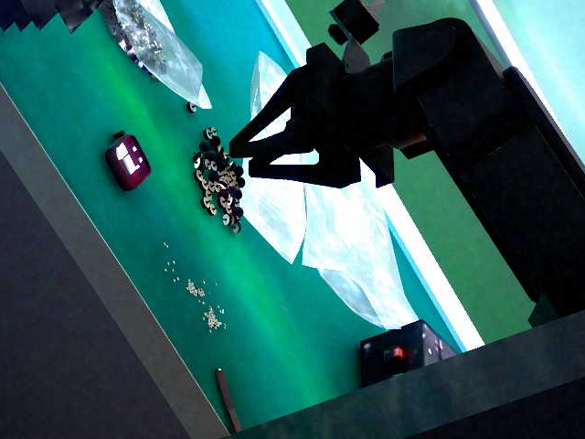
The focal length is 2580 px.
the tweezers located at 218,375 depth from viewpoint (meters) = 1.81
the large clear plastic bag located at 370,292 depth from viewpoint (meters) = 1.97
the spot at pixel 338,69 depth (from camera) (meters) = 1.85
